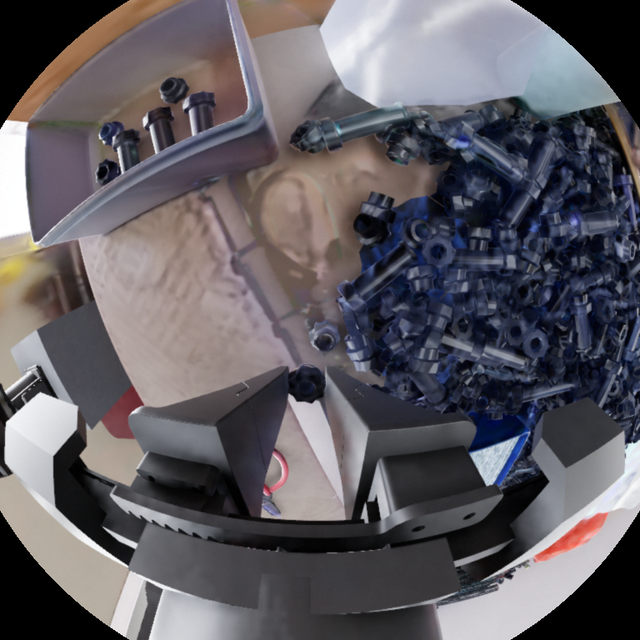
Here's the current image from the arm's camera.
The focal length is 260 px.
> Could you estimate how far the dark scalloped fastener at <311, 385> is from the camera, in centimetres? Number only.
12.3
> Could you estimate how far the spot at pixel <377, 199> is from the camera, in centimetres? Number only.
11.3
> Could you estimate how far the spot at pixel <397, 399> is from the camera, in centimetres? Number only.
6.8
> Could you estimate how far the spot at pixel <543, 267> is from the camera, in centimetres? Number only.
11.6
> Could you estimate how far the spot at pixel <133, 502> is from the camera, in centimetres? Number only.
3.7
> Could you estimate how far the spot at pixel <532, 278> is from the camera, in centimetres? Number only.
12.7
